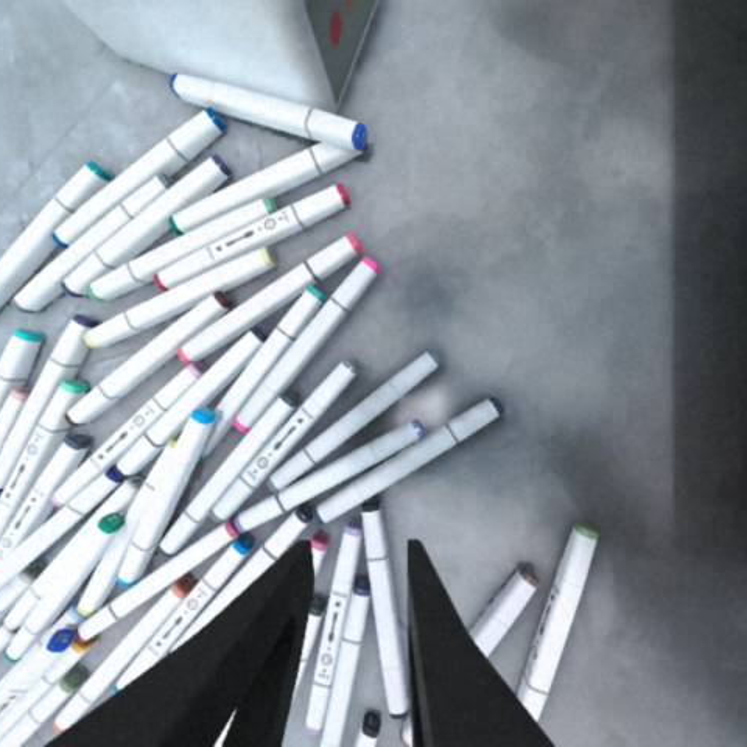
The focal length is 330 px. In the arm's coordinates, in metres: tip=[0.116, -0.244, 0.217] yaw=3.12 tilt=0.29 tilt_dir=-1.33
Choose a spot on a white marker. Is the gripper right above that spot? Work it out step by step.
White marker: at (567, 575)
Going straight down, the gripper lands at: (402, 438)
Error right in the image ≈ 0.111 m
Error up in the image ≈ -0.090 m
Image right, in the arm's axes = (cos(yaw), sin(yaw)) = (cos(3.12), sin(3.12)) = (-1.000, 0.022)
Image up, in the arm's axes = (-sin(yaw), cos(yaw)) = (-0.022, -1.000)
Move = error right × image right + error up × image up = 0.111 × (-1.000, 0.022) + (-0.090) × (-0.022, -1.000) = (-0.109, 0.092) m
Target = tip + move = (0.116, -0.244) + (-0.109, 0.092) = (0.007, -0.152) m
Length of the move = √((-0.109)² + 0.092²) = 0.143 m
Lined up (within 0.02 m)? 0.143 ≥ 0.02, so no
